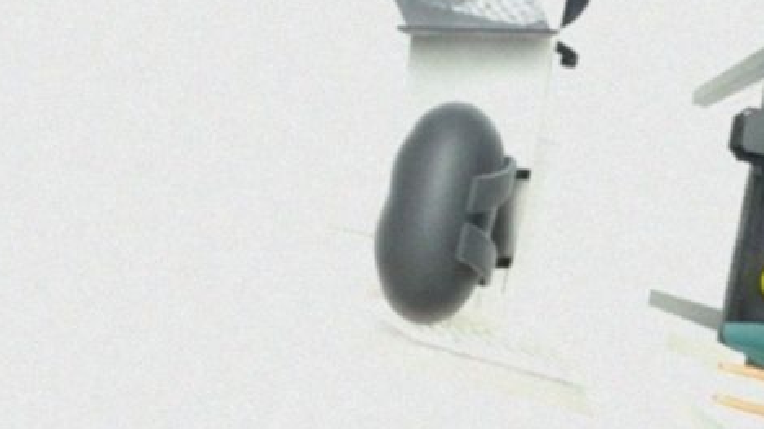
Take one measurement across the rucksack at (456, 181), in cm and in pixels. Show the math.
True span ≈ 38.5 cm
Endpoints: (425, 324), (474, 104)
Apparent span = √((474 - 425)² + (324 - 104)²) = 225 px
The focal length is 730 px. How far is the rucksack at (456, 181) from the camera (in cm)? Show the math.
Depth = focal length · true span / apparent span = 730 · 38.5 / 225 = 124.9 cm
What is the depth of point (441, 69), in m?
1.545
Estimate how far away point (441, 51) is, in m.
1.548
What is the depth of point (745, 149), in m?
1.379
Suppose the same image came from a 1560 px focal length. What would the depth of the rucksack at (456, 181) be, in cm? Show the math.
Depth = focal length · true span / apparent span = 1560 · 38.5 / 225 = 266.9 cm
